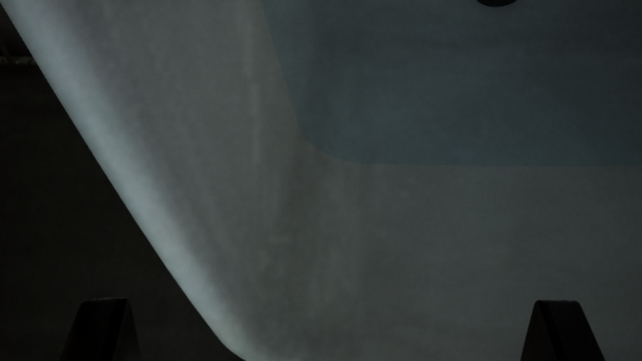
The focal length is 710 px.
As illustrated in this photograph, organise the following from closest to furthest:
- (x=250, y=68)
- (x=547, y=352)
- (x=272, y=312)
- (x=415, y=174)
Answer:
(x=547, y=352)
(x=250, y=68)
(x=272, y=312)
(x=415, y=174)

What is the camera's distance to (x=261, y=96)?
0.901ft

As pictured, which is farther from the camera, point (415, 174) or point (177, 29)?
point (415, 174)

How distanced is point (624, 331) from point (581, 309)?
0.21 metres

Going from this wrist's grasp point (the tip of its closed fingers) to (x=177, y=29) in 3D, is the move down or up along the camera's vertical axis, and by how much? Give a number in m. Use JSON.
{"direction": "up", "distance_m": 0.065}

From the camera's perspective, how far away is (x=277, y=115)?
0.975ft

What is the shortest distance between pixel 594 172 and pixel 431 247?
0.09m

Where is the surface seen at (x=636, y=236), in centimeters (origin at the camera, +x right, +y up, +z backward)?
(14.2, -2.5, -31.9)

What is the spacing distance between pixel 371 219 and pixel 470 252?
4.8cm

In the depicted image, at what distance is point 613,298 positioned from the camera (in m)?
0.31

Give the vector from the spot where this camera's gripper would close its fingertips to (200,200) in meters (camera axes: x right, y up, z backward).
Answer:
(-0.039, 0.017, -0.095)

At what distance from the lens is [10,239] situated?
387mm

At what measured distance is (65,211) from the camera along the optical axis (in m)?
0.39

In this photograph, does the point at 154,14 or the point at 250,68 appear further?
the point at 250,68

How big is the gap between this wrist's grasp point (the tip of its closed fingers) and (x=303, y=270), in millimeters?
189

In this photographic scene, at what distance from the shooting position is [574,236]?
32.3cm

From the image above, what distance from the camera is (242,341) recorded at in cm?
27.7

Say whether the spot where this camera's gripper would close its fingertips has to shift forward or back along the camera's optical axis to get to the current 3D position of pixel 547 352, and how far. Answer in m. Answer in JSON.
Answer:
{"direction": "back", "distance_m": 0.019}

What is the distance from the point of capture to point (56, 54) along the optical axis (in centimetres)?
15.1

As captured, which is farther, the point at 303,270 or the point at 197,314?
the point at 197,314

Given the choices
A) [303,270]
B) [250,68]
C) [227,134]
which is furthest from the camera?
[303,270]

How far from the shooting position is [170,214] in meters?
0.20

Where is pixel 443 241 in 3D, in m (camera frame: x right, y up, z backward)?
(0.056, -0.028, -0.327)

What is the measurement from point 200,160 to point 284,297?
0.335ft

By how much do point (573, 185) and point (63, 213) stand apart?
10.59 inches

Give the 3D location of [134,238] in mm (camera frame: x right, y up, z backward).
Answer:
(-101, -31, -383)

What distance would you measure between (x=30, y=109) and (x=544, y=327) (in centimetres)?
39.6
